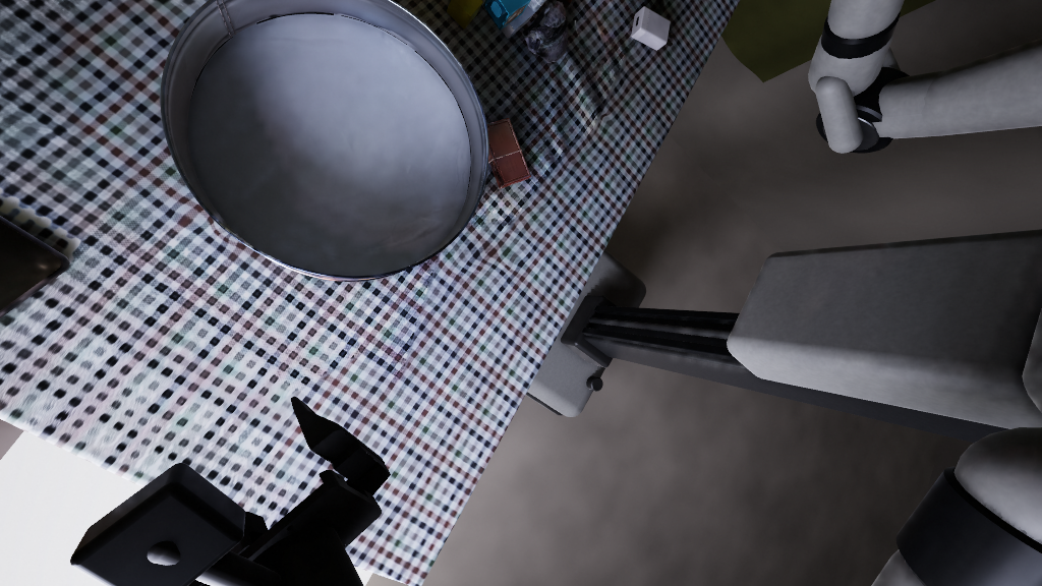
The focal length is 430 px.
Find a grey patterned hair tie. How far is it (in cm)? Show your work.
Location: (540, 34)
Endpoints: (534, 53), (565, 18)
Span in pixels = sqrt((565 - 534)**2 + (53 - 18)**2) = 47 px
Actual span ~ 6.2 cm
Distance from the camera = focal length * actual span / span in pixels = 430 * 6.2 / 47 = 56.7 cm
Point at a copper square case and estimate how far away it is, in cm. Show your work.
Location: (501, 157)
Endpoints: (492, 122), (515, 184)
Span in pixels = sqrt((515 - 492)**2 + (184 - 122)**2) = 66 px
Actual span ~ 7.7 cm
Distance from the camera = focal length * actual span / span in pixels = 430 * 7.7 / 66 = 50.2 cm
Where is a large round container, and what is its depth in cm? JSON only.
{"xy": [358, 164], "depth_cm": 45.5}
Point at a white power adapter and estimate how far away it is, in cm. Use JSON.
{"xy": [645, 27], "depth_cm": 59.2}
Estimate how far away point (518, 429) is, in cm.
134.8
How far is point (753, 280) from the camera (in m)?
1.78
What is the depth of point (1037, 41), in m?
0.38
